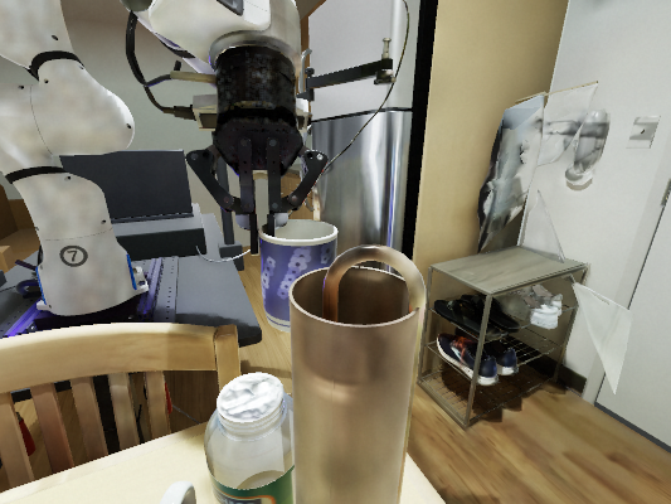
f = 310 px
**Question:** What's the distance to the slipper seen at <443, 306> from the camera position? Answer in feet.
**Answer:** 4.5 ft

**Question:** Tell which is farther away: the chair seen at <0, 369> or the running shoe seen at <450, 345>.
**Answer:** the running shoe

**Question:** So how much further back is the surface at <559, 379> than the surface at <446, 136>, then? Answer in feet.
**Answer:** 1.1 ft

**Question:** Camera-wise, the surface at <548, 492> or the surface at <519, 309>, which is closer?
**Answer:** the surface at <548, 492>

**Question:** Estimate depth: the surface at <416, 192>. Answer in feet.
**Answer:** 4.1 ft

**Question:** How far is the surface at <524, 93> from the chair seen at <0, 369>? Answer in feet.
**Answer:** 5.8 ft

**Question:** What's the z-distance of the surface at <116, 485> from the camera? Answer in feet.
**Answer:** 1.1 ft

